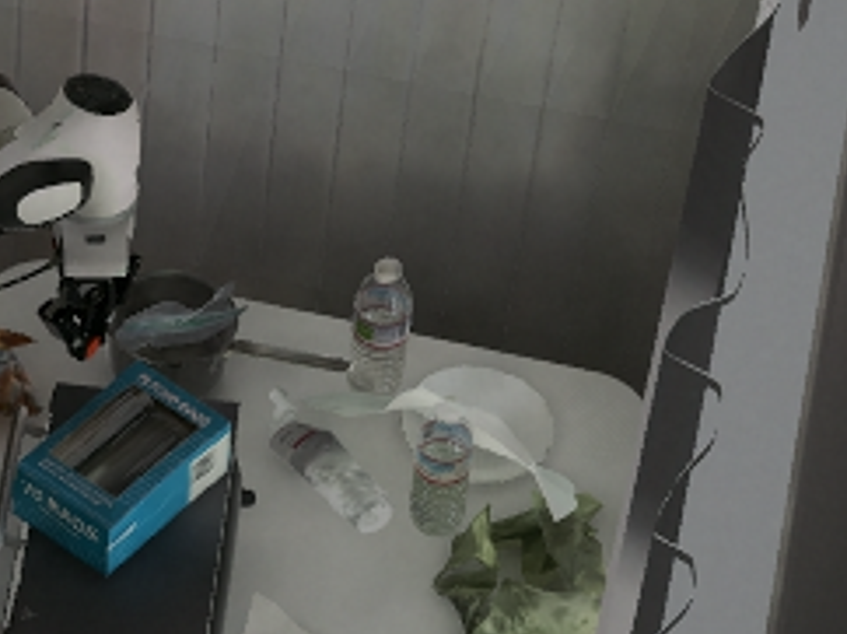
How long is the blue box at pixel (134, 457) in actual size?
21 cm

Width of the blue box at pixel (134, 457) greater than 10 cm? (Y/N)
Y

Depth to the water bottle at pixel (379, 373), please.
444 cm

